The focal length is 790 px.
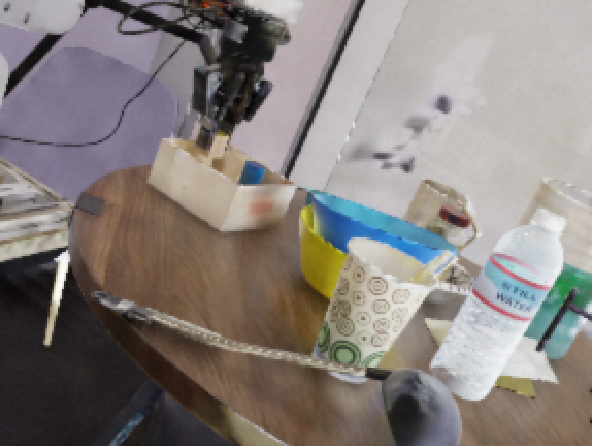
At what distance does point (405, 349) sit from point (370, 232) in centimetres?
13.3

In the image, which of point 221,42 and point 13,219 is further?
point 13,219

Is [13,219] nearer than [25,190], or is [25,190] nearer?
[13,219]

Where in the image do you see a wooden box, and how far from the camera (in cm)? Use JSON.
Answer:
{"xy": [178, 160], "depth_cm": 96.3}

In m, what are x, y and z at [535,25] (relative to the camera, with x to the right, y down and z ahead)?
(0.703, -0.579, 2.411)

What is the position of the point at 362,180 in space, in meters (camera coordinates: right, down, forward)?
(0.223, -0.142, 2.716)

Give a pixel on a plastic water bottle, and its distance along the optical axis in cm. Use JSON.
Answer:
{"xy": [489, 302], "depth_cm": 75.6}

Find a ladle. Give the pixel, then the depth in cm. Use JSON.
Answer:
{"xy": [421, 420], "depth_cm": 58.1}

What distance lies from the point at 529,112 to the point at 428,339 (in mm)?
1696

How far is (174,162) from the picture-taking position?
3.173ft

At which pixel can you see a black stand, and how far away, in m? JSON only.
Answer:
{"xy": [588, 316], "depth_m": 0.894}

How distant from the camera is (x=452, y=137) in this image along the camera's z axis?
2551mm

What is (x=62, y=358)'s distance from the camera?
7.879 feet

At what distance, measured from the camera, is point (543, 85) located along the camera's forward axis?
2.41 meters

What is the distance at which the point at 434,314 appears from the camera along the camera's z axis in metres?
0.98

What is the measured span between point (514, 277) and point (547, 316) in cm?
25.1

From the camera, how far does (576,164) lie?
2.37 metres

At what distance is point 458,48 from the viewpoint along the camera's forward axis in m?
2.53

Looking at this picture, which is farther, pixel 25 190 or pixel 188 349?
pixel 25 190

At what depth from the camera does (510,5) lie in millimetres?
2443

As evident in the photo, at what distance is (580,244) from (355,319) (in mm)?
377
